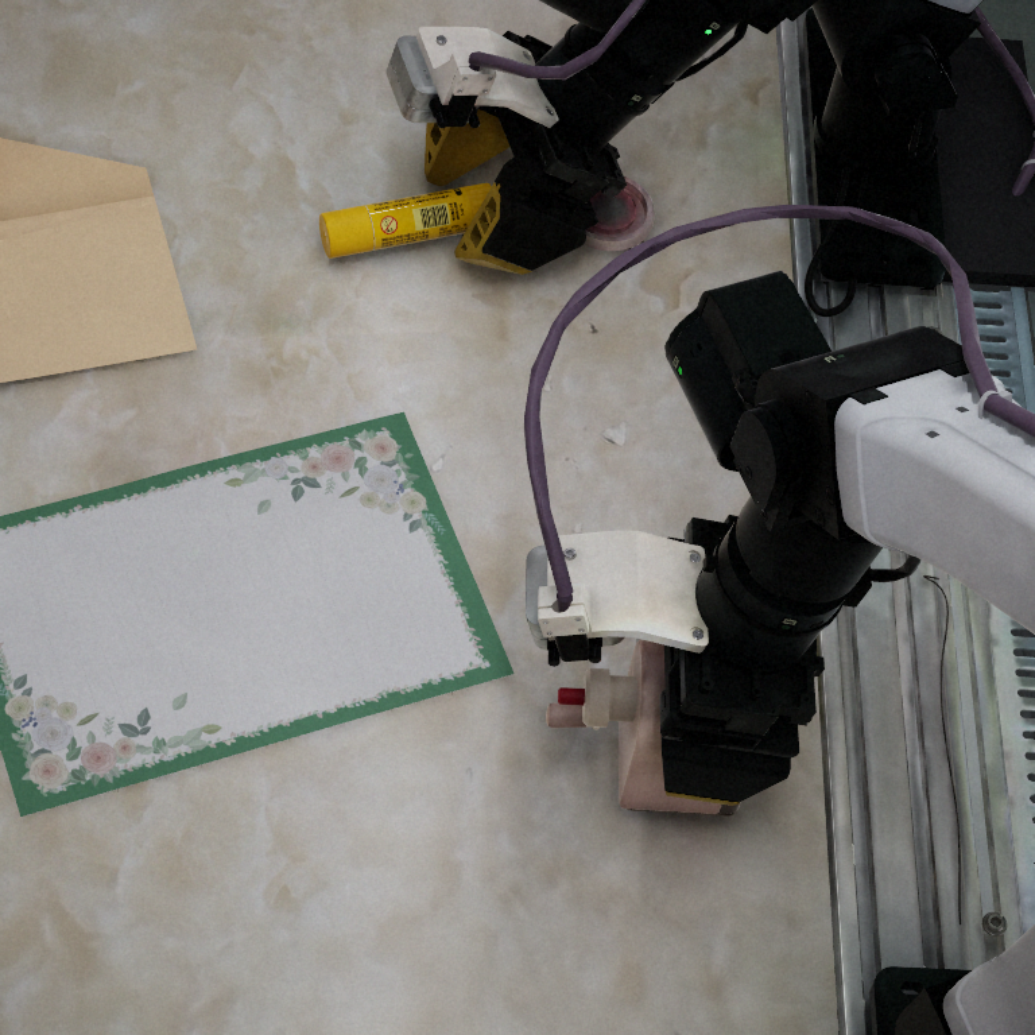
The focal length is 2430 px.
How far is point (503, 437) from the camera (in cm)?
127.8
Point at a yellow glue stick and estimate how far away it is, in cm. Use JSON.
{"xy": [435, 214], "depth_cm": 132.7}
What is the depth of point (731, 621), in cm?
103.1
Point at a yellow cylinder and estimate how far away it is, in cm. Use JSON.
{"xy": [352, 224], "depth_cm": 131.6}
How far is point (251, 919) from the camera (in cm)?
111.8
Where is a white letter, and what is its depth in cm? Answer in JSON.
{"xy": [302, 594], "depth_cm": 121.4}
